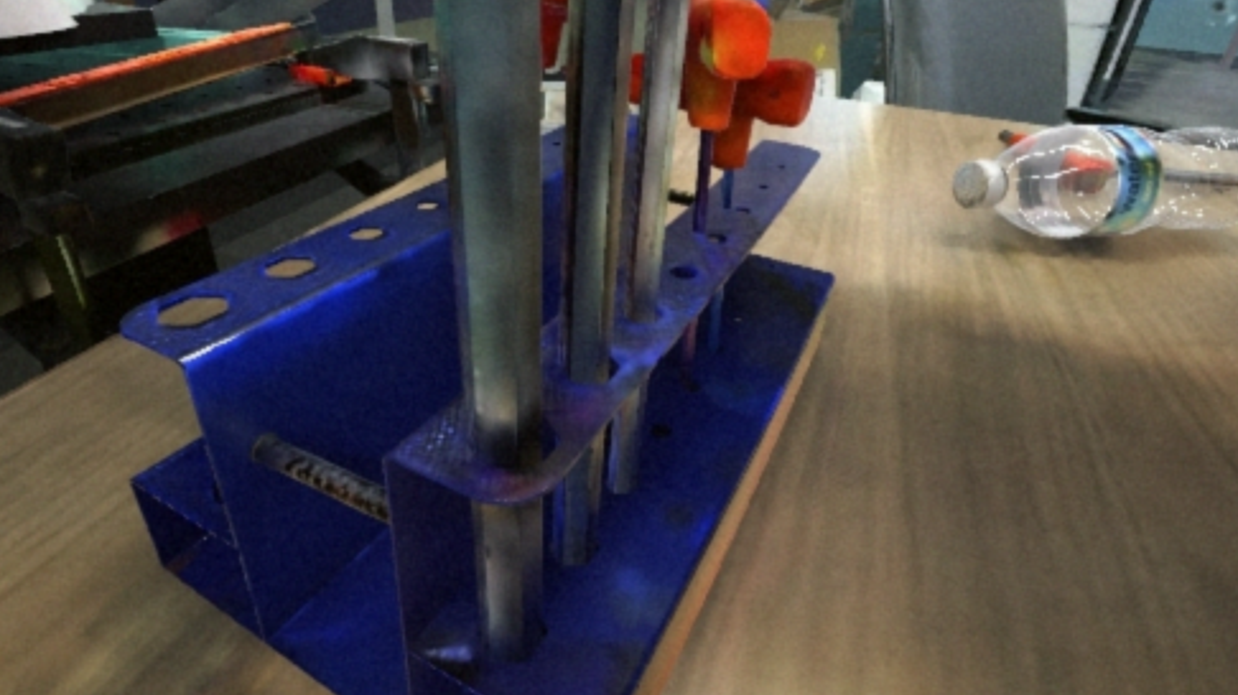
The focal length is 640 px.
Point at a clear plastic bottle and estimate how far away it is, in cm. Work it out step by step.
Location: (1236, 164)
Opposite edges: (1138, 127), (1138, 231)
Size in pixels = 231 - 127 = 104 px
Physical size ~ 5.9 cm
Depth = focal length * physical size / size in pixels = 640 * 5.9 / 104 = 36.3 cm
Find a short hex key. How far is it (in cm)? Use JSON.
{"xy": [727, 49], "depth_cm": 12.9}
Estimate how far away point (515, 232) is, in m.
0.07
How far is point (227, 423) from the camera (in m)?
0.12
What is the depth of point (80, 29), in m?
0.38
